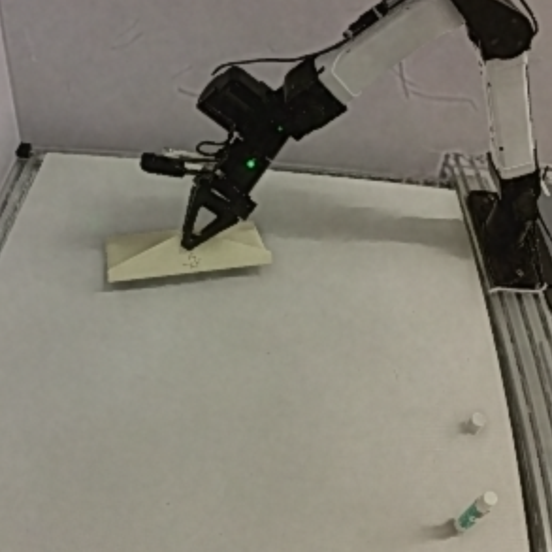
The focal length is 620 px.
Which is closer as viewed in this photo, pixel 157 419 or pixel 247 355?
pixel 157 419

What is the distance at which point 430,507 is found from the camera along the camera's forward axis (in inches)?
25.85

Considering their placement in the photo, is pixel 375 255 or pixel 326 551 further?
pixel 375 255

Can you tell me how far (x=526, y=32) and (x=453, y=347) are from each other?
40.9 centimetres

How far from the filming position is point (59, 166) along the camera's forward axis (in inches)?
38.38

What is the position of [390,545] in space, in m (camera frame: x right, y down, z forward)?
(0.128, 0.288, 0.623)

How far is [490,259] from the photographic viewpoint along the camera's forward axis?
0.899 m

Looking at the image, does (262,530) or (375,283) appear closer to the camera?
(262,530)

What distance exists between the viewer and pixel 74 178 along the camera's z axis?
3.147ft

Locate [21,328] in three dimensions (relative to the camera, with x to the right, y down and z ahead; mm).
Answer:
(-325, 70, 754)

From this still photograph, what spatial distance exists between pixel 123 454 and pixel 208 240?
29.8cm

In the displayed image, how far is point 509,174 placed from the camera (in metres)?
0.809

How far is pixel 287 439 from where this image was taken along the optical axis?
698 mm

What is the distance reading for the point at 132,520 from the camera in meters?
0.610

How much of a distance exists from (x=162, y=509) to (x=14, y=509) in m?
0.161

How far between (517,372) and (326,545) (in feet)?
1.126

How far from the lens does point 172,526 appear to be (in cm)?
61.2
